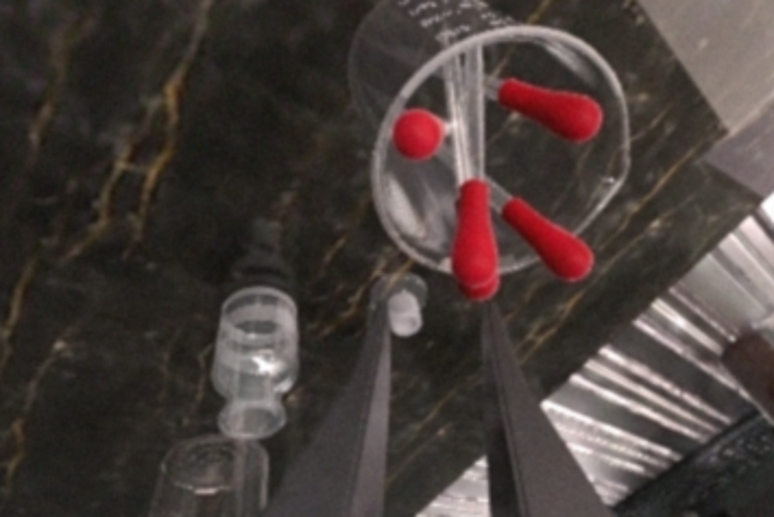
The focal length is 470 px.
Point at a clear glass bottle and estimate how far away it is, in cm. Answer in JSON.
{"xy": [247, 313], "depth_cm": 26.4}
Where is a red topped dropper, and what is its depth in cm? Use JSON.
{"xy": [472, 232], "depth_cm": 14.1}
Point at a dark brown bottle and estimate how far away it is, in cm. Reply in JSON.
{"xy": [766, 365], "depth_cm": 43.1}
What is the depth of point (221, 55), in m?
0.208
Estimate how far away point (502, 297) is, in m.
0.345
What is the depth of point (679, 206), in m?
0.333
